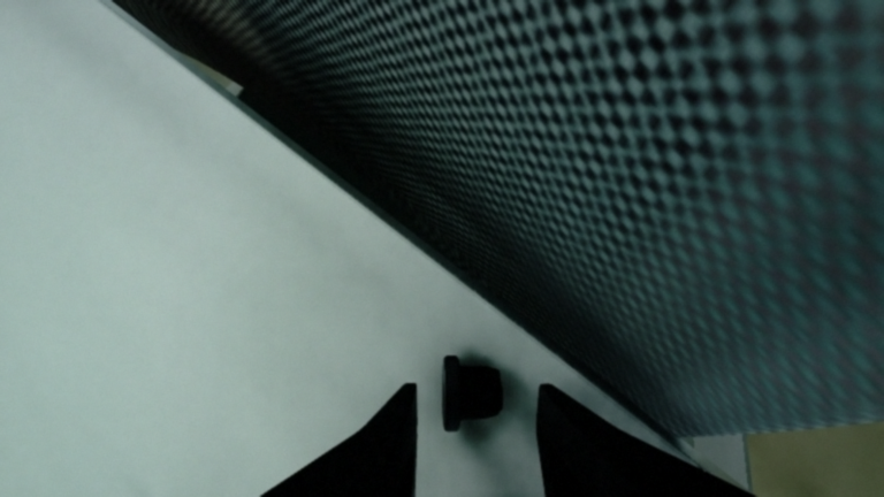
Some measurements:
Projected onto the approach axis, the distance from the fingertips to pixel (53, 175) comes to 8.0 cm.
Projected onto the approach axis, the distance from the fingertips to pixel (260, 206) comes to 5.3 cm.
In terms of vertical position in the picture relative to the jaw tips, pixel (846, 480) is further down.
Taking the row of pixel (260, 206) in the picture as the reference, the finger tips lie below it.
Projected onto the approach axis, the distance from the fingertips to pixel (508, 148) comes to 1.6 cm.
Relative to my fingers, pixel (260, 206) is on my left.
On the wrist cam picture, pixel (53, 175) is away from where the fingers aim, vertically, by 3.9 cm up.
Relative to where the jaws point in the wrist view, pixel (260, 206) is 3.5 cm up.
